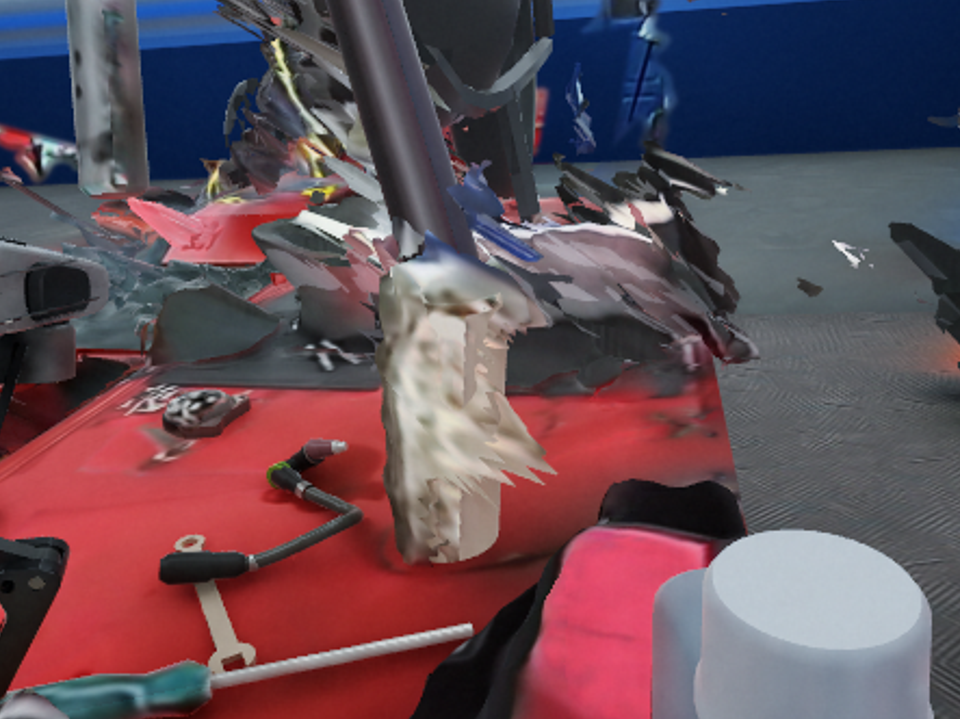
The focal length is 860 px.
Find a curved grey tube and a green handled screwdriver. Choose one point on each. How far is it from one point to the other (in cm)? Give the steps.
Curved grey tube: at (206, 561), depth ≈ 51.6 cm
Green handled screwdriver: at (139, 700), depth ≈ 40.9 cm
Gap across the image ≈ 3.0 cm
Depth gap = 51.6 - 40.9 = 10.7 cm
Distance = √(gap across the image² + depth gap²) = √(3.0² + 10.7²) = 11.1 cm
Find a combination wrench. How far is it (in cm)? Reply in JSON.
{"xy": [204, 590], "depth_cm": 51.6}
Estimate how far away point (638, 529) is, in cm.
46.7
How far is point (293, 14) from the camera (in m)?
0.939
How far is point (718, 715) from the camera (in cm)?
13.6
